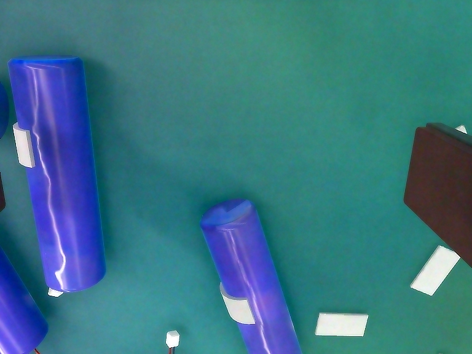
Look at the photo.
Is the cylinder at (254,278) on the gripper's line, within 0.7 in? No
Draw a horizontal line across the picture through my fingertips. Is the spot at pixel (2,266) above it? No.
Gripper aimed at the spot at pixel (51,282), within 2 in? No
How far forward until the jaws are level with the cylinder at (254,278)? Still 0.6 in.
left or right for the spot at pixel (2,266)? Easy: left.
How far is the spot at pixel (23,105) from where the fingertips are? I'd put it at 2.0 in.
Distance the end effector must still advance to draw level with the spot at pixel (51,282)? Something like 0.6 in.
